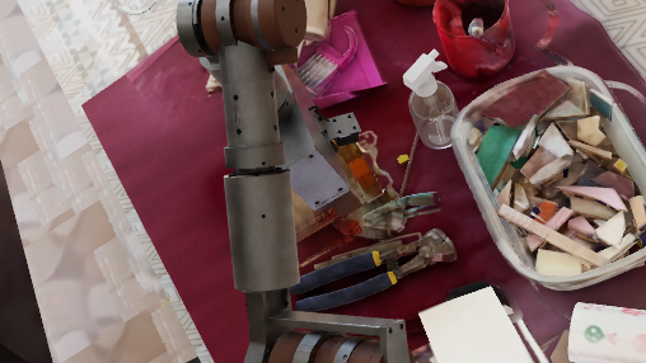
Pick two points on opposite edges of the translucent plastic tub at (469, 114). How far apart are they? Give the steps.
Physical size ≈ 19.9 cm
Edges: (483, 217), (639, 139)
Size in the image = √((639 − 483)² + (217 − 139)²) = 174 px
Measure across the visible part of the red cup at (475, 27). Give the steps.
Physical size ≈ 9.2 cm
Edges: (438, 34), (510, 21)
Size in the image = √((510 − 438)² + (34 − 21)²) = 73 px
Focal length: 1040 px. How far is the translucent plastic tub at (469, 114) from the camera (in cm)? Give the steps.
Distance from the camera = focal length × physical size ÷ size in the image = 1040 × 19.9 ÷ 174 = 118.9 cm
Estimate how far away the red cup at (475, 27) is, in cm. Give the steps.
Distance from the camera = focal length × physical size ÷ size in the image = 1040 × 9.2 ÷ 73 = 131.1 cm
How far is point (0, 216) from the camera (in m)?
1.034
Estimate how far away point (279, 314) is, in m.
0.916
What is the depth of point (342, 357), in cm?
85.3
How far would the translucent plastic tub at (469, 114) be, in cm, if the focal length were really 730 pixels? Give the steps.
Distance from the camera = focal length × physical size ÷ size in the image = 730 × 19.9 ÷ 174 = 83.5 cm
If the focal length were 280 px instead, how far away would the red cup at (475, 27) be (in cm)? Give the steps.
Distance from the camera = focal length × physical size ÷ size in the image = 280 × 9.2 ÷ 73 = 35.3 cm
